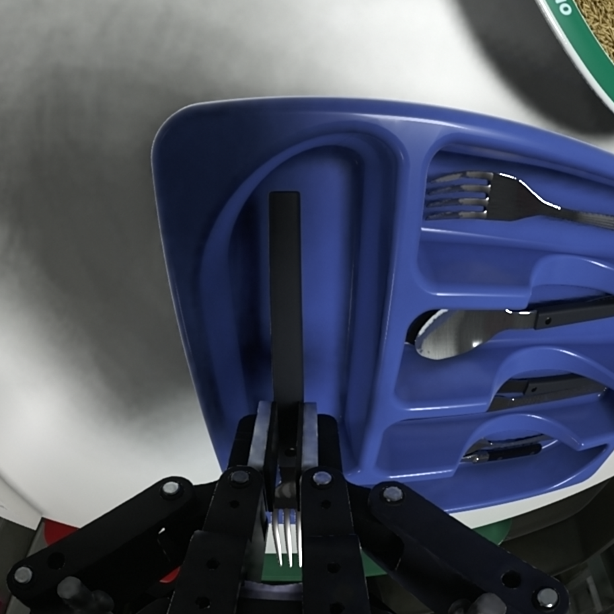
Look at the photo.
Can you tell how far the black-handled spoon at pixel [450, 328] is from the camera?

181mm

Can you tell how far the ribbed fork at pixel [517, 204] is from the camera?

147mm

Can you tell how far the surface at [49, 363] is from the camera?

219mm

Can you tell how far the surface at [61, 376] is from the camera?

226mm

